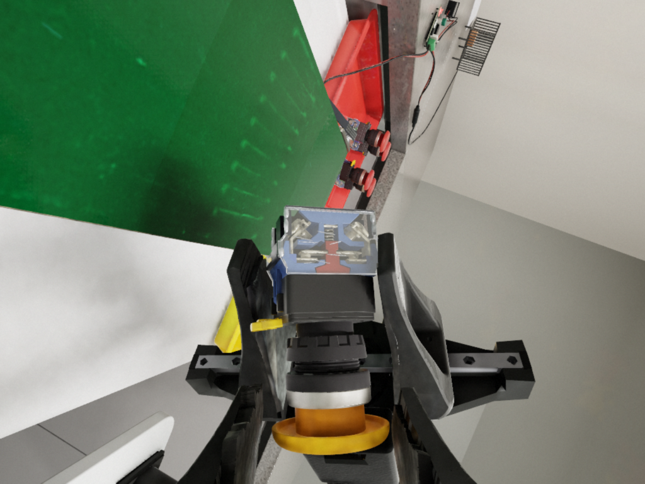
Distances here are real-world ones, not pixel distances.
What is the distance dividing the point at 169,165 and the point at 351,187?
1.867 ft

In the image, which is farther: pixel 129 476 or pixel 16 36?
pixel 129 476

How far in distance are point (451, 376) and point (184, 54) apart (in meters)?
0.180

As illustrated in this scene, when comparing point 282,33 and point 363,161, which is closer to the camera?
point 282,33

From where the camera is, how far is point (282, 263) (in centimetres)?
12.1

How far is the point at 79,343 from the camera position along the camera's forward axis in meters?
0.265

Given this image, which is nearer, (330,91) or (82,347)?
(82,347)

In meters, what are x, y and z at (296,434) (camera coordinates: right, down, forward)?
(-0.008, 0.059, 0.117)

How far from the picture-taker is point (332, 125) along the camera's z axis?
0.363 m

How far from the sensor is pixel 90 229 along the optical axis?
23.4cm

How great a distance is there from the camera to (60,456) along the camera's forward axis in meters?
0.982

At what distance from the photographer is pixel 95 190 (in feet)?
0.454

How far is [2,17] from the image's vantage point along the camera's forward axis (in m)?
0.094

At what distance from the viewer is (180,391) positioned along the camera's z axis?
3.079ft

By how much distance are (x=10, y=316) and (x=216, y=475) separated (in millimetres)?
183

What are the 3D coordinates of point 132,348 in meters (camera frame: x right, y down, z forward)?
(-0.163, 0.091, 0.328)

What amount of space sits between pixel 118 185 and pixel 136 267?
0.527 ft
